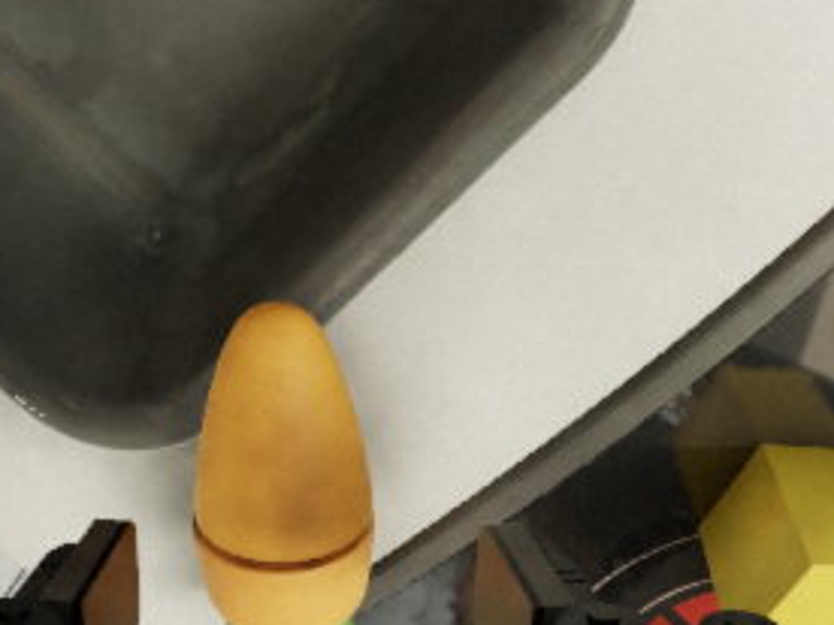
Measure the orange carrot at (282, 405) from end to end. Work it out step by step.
Physical span ≈ 4.8 cm
Endpoints: (282, 302), (282, 561)
Apparent span = 561 - 302 = 259 px
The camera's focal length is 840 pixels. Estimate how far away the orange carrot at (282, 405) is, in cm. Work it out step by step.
Depth = focal length * physical span / apparent span = 840 * 4.8 / 259 = 15.6 cm
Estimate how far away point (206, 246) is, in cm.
23.2
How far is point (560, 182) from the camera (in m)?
0.152
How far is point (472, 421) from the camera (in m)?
0.176
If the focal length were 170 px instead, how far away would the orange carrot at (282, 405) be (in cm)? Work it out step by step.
Depth = focal length * physical span / apparent span = 170 * 4.8 / 259 = 3.2 cm
